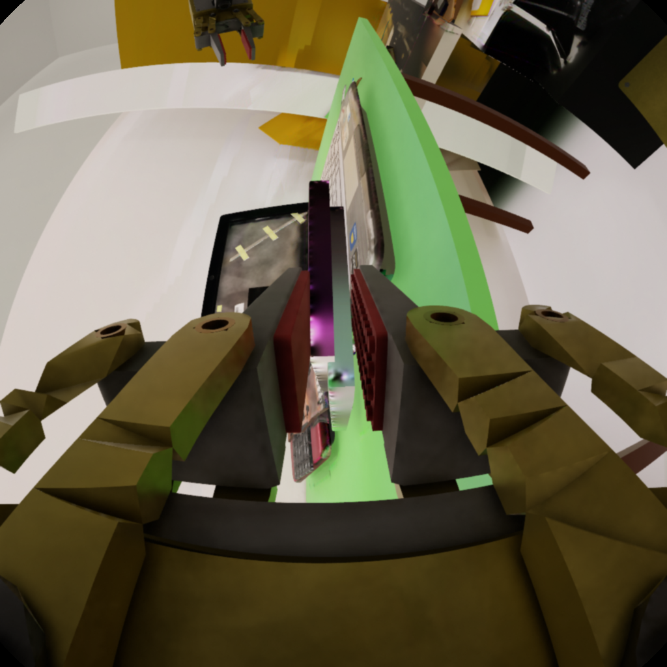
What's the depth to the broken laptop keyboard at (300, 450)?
42.1 cm, roughly.
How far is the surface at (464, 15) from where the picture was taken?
Approximately 41.2 cm.
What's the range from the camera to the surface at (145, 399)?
It's about 2.5 cm away.
